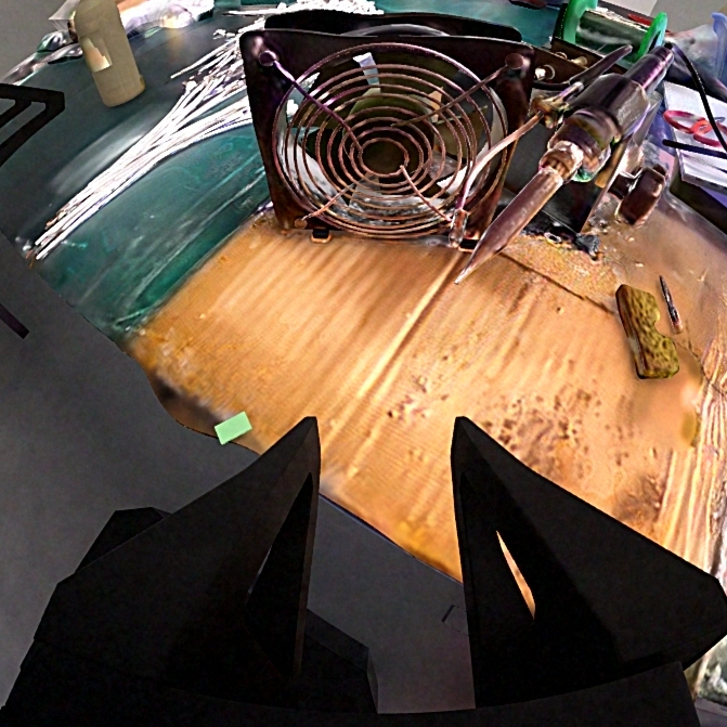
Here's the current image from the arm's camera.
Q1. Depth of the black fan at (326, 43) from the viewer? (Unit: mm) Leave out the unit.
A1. 138

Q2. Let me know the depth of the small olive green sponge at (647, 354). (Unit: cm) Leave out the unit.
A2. 19.3

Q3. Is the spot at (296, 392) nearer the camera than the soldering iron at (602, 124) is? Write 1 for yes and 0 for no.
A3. 0

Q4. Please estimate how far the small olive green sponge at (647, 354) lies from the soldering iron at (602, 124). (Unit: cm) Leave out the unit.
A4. 13.5

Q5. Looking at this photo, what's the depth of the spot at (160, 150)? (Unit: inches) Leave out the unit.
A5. 12.3

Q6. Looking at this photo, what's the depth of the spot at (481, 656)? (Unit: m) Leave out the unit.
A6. 0.068

